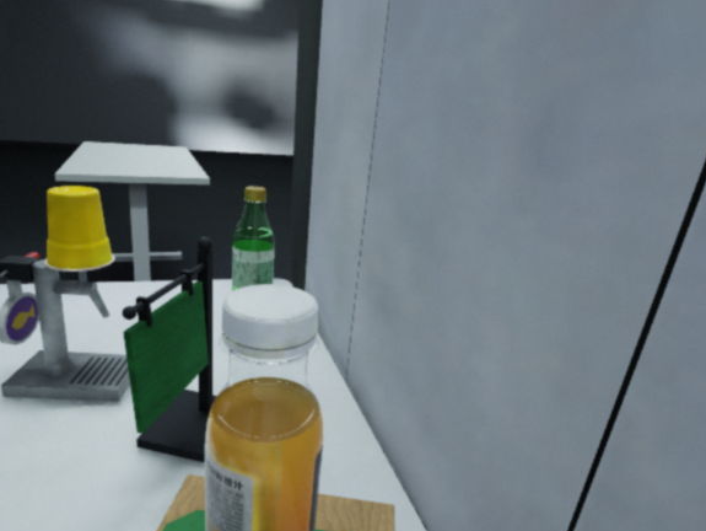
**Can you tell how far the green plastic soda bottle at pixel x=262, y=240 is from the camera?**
Approximately 67.5 centimetres.

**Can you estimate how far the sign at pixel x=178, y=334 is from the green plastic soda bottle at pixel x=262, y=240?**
Estimated: 25.1 centimetres.

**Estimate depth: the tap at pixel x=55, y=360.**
The tap at pixel x=55, y=360 sits about 57.7 centimetres away.

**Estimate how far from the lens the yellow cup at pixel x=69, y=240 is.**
51.2 centimetres from the camera.

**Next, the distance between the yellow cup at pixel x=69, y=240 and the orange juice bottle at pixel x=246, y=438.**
I get 43.6 centimetres.

